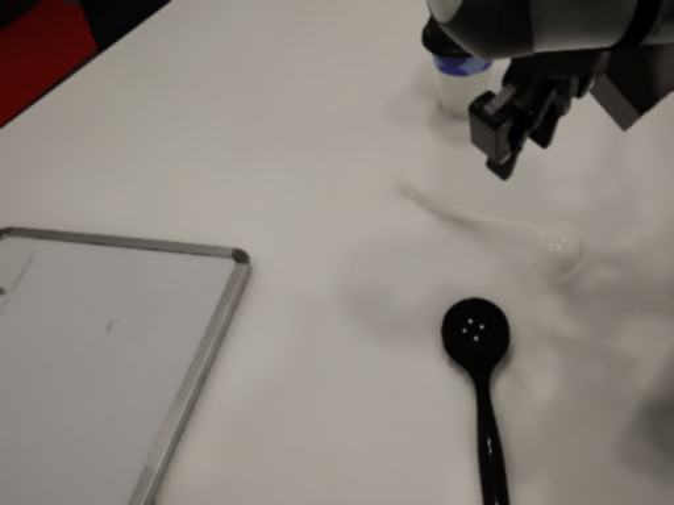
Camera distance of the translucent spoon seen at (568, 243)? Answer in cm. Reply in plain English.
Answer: It's about 93.2 centimeters away.
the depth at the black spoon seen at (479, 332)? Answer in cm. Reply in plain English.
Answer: Roughly 92.7 centimeters from the viewpoint.
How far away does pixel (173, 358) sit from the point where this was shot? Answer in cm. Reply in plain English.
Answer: That's 94.2 centimeters.
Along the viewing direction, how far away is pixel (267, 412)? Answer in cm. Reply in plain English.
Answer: I'd estimate 90.1 centimeters.
